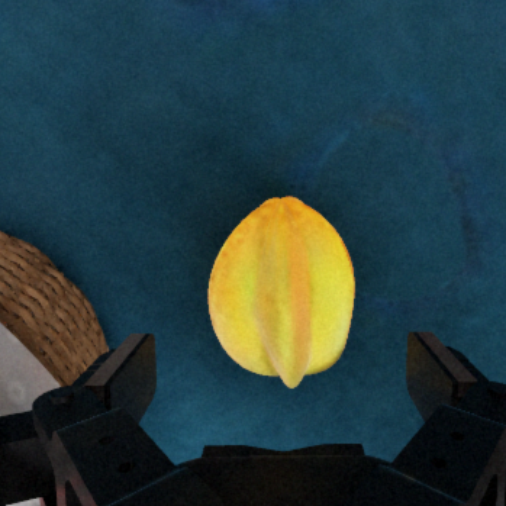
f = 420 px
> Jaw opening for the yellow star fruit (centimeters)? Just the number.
7.1
